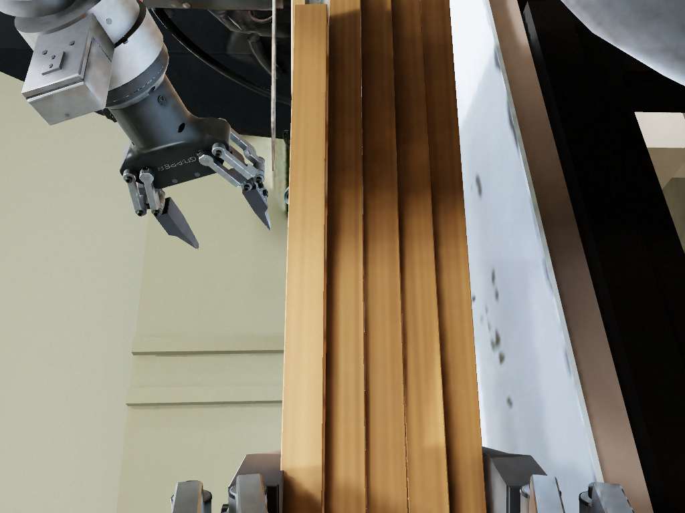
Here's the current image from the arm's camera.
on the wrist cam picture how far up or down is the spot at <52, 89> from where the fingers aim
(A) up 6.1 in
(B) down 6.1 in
A
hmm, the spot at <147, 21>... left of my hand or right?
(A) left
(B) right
A
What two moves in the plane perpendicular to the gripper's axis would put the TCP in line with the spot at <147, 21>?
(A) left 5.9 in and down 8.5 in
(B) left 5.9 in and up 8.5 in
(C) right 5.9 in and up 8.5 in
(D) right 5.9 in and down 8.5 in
B
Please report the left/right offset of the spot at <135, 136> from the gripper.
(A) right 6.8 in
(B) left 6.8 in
B
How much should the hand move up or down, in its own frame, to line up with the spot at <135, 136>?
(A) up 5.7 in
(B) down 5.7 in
A
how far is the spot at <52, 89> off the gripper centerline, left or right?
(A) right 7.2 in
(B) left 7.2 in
B
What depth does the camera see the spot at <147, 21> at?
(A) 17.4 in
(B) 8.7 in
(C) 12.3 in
A
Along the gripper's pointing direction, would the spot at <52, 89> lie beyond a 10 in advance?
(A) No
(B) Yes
A
